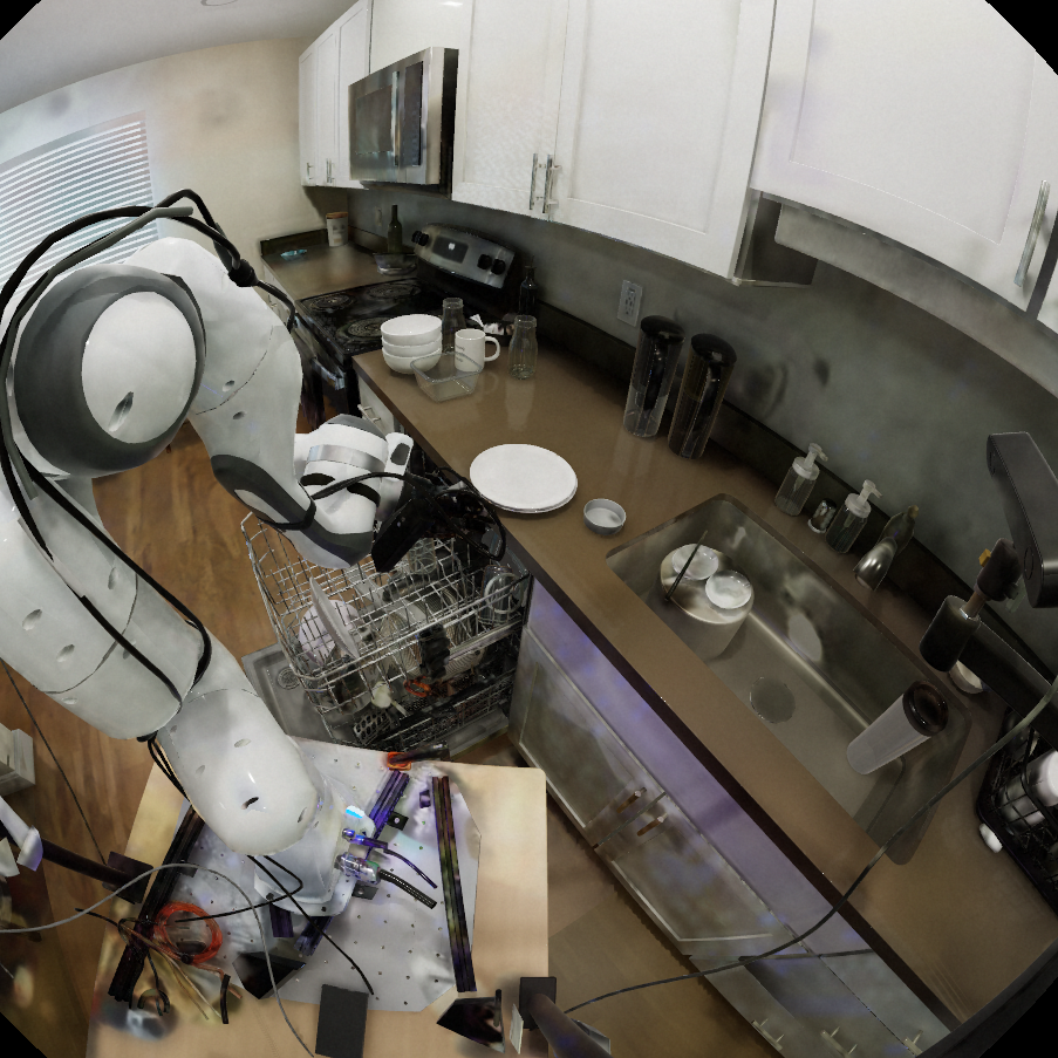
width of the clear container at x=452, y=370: 6 inches.
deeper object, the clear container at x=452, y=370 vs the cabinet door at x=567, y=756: The clear container.
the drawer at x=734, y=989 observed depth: 28 inches.
